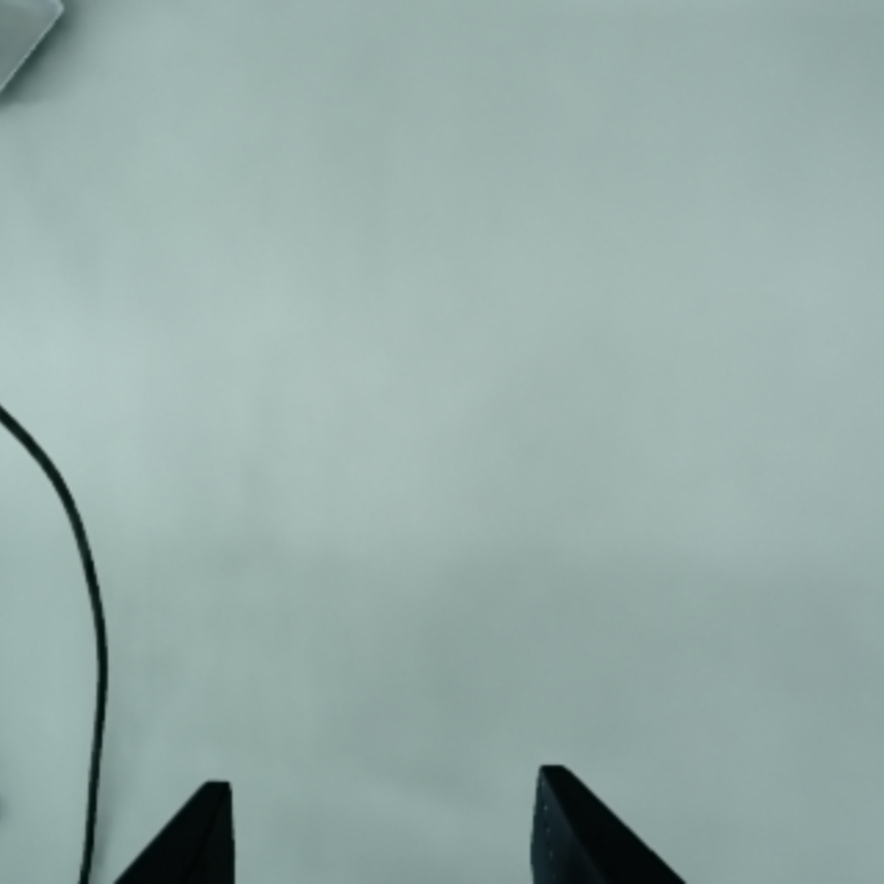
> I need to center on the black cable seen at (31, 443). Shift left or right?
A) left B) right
A
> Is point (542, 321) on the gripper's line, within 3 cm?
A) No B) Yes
A
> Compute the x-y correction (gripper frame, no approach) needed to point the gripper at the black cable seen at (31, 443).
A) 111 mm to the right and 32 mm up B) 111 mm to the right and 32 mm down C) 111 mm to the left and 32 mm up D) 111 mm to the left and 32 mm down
D
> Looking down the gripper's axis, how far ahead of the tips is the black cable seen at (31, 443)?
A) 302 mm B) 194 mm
B
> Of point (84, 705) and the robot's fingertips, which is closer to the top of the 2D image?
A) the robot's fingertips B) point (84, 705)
B
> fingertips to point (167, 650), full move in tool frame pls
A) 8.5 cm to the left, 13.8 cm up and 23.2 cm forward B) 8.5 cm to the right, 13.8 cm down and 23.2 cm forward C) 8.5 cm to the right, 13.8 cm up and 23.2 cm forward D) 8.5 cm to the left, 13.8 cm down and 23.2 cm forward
D
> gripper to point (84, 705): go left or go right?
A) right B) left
B
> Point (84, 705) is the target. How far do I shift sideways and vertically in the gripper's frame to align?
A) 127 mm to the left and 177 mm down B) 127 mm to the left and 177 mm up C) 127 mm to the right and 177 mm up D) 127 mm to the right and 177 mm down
A
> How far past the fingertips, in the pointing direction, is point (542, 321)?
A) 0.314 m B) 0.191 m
B
